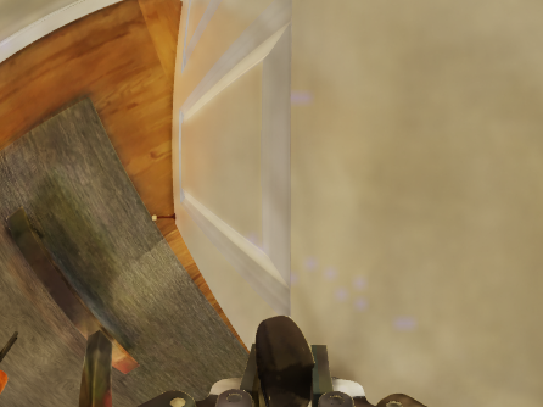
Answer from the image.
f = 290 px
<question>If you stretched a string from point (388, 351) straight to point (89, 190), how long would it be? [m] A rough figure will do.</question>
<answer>0.97m</answer>
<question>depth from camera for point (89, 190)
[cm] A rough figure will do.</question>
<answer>83cm</answer>
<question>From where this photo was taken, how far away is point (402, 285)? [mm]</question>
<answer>108mm</answer>
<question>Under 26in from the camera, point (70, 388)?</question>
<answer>no</answer>
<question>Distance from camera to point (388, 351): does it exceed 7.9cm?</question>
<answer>yes</answer>
